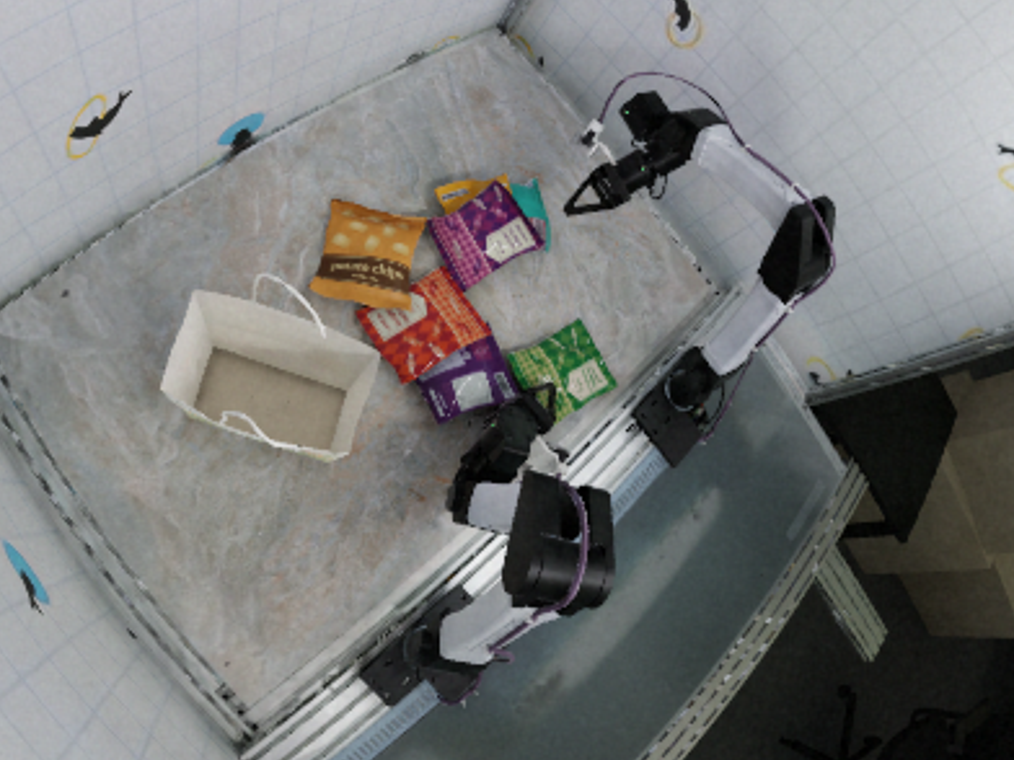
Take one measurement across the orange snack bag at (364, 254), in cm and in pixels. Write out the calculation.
Actual size: about 13.9 cm
Opposite edges: (323, 246), (410, 265)
Size in the image = sqrt((410 - 323)^2 + (265 - 246)^2) = 89 px
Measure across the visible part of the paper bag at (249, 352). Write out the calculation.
Actual size: about 22.0 cm
Opposite edges: (181, 329), (369, 394)
Size in the image = sqrt((369 - 181)^2 + (394 - 329)^2) = 199 px
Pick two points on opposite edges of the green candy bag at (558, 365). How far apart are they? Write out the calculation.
Actual size: about 12.6 cm
Opposite edges: (543, 338), (581, 406)
Size in the image = sqrt((581 - 543)^2 + (406 - 338)^2) = 78 px
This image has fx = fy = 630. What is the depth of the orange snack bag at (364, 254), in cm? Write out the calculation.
Depth = focal length * actual size / size in the image = 630 * 13.9 / 89 = 98.4 cm
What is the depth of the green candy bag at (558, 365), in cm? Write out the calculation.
Depth = focal length * actual size / size in the image = 630 * 12.6 / 78 = 101.8 cm
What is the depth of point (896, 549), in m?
1.901
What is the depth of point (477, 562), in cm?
90.6
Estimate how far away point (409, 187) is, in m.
1.045
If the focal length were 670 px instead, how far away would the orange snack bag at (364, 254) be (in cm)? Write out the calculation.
Depth = focal length * actual size / size in the image = 670 * 13.9 / 89 = 104.6 cm
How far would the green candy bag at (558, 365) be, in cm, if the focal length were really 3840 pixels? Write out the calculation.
Depth = focal length * actual size / size in the image = 3840 * 12.6 / 78 = 620.3 cm
